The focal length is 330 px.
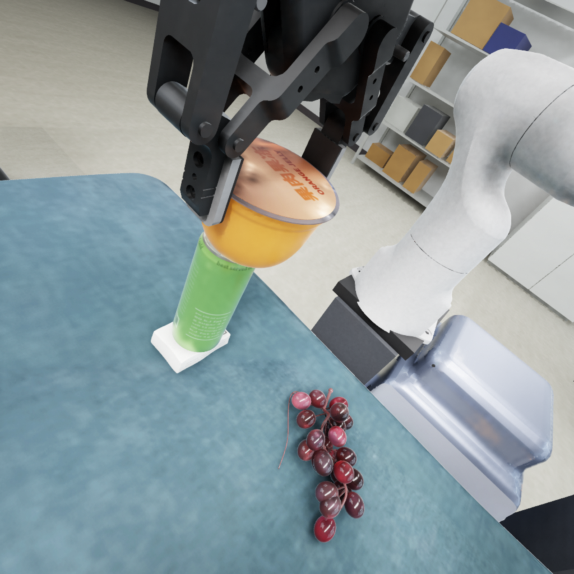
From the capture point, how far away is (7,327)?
12.85 inches

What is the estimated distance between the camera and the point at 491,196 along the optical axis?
0.43m

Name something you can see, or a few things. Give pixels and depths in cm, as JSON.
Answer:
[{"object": "red grapes", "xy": [306, 448], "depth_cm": 33.4}, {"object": "white box", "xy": [165, 347], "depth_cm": 36.2}, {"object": "green can", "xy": [212, 294], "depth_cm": 30.3}]

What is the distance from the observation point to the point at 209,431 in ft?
1.10

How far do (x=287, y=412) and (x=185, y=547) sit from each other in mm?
157

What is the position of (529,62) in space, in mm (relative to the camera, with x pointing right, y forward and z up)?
(275, 375, 254)

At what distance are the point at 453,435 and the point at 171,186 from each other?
191.8 centimetres

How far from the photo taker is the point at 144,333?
0.38m

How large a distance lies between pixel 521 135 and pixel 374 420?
1.255 feet

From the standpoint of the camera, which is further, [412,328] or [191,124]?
[412,328]

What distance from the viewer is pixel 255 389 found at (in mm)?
392

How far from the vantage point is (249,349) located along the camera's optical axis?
0.43 m

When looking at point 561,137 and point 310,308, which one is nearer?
point 561,137

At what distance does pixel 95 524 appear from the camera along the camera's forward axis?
25.4 cm

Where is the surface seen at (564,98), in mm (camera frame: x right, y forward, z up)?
(290, 346, 197)

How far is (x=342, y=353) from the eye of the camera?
61.1 cm

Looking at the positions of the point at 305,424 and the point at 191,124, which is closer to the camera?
the point at 191,124

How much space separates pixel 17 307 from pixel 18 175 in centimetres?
162.0
